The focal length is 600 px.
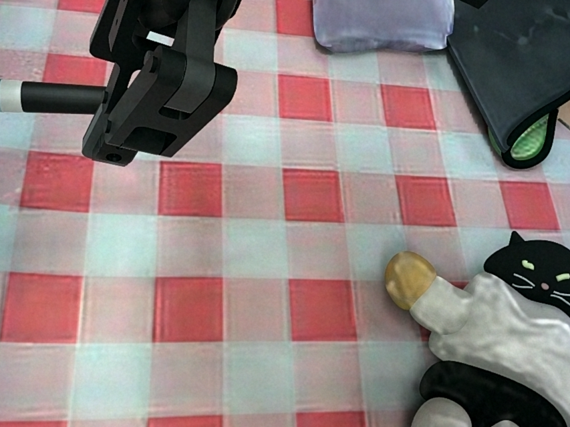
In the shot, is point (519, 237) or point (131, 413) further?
point (519, 237)

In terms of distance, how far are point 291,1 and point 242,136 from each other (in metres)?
0.144

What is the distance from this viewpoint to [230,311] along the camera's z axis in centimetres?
35.9

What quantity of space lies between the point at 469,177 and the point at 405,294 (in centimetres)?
12.7

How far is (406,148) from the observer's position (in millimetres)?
444

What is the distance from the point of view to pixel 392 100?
0.463m

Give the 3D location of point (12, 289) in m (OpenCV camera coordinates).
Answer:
(-0.154, 0.043, 0.339)

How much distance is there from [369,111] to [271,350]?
200 mm

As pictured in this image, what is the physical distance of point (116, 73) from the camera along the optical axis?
0.721 feet

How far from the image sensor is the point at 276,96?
17.39 inches

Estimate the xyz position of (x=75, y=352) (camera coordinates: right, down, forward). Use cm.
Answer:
(-11.5, 7.7, 33.1)

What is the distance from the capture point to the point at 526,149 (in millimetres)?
463

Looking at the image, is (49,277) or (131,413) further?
(49,277)

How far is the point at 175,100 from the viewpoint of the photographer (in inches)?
7.23

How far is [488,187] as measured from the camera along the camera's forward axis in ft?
1.452

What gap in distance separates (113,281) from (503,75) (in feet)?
1.088

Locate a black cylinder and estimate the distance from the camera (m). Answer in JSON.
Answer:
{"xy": [50, 102], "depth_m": 0.286}

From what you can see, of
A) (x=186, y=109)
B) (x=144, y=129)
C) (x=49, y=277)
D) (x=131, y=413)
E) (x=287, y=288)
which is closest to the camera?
(x=186, y=109)
